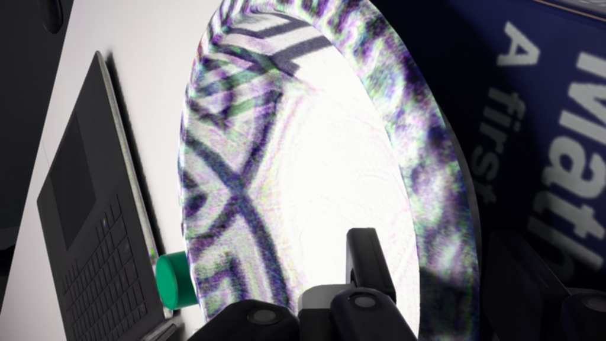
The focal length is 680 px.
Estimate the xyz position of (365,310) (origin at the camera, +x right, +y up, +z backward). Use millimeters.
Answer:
(11, -24, -118)

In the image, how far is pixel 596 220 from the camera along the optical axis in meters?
0.151

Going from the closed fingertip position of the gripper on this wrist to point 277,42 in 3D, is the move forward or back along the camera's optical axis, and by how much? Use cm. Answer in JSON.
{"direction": "forward", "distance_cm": 4.8}

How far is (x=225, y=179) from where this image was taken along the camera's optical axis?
10.08 inches

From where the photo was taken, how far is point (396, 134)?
0.148 metres

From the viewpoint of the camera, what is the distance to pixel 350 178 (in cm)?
22.4

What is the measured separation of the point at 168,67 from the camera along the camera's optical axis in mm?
465

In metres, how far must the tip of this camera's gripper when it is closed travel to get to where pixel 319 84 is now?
0.085

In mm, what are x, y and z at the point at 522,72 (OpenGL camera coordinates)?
(52, 23, -163)

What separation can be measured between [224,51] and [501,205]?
10.2cm

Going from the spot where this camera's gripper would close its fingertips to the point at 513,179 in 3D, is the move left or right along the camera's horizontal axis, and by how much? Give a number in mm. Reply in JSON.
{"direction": "right", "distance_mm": 21}

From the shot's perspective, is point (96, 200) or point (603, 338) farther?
point (96, 200)

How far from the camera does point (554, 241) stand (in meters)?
0.161

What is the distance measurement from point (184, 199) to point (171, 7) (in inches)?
9.15

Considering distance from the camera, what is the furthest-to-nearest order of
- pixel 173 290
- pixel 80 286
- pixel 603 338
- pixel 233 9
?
pixel 80 286, pixel 173 290, pixel 233 9, pixel 603 338

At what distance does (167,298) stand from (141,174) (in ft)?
0.668

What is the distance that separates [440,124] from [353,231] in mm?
35

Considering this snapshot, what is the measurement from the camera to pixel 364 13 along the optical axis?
0.156m

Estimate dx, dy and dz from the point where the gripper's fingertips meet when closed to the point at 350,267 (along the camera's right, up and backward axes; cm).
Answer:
(-2.1, 0.1, 1.4)

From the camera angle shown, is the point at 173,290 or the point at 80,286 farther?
the point at 80,286

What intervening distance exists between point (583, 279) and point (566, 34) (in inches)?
2.18

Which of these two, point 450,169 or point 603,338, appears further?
point 450,169

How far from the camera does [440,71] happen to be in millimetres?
185

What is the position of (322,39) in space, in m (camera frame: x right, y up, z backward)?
(0.006, 0.041, -0.211)

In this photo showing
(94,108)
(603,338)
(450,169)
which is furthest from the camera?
(94,108)

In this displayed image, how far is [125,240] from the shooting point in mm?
550

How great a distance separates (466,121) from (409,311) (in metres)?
0.063
